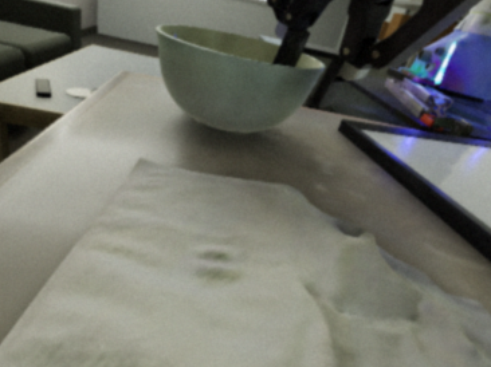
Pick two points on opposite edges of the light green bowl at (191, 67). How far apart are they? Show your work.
True size ≈ 12.1 cm
Edge pixels: (161, 68), (305, 100)
Size in the image = √((305 - 161)² + (100 - 68)²) = 148 px
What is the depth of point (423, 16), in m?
0.16
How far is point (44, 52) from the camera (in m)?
1.71
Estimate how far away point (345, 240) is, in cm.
15.9
